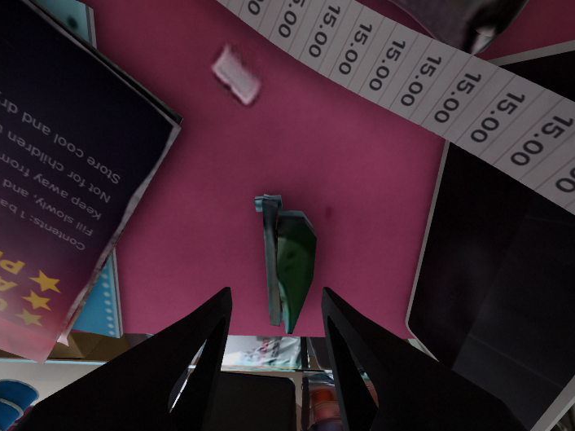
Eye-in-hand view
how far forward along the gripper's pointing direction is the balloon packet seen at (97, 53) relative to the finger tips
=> 0.022 metres
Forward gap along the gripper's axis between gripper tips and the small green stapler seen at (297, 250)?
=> 0.010 metres
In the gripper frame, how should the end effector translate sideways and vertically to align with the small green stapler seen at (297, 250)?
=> 0.012 metres right, 0.024 metres up
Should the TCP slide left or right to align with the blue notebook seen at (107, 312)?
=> left
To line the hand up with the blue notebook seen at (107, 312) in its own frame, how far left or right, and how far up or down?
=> 0.127 metres left, 0.038 metres down
